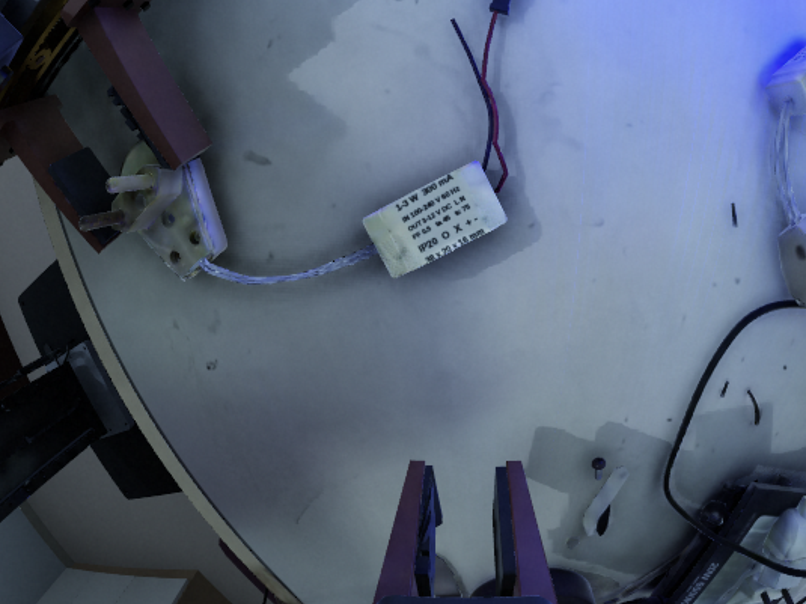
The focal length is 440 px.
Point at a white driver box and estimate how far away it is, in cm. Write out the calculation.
Location: (401, 226)
Edge pixels: (376, 248), (492, 191)
Size in the image = sqrt((492 - 376)^2 + (248 - 191)^2) = 129 px
Real size: about 3.8 cm
Depth = focal length * real size / size in the image = 440 * 3.8 / 129 = 13.0 cm
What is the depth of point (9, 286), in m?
0.933
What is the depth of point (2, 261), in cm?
91.5
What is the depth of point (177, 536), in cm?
110.8
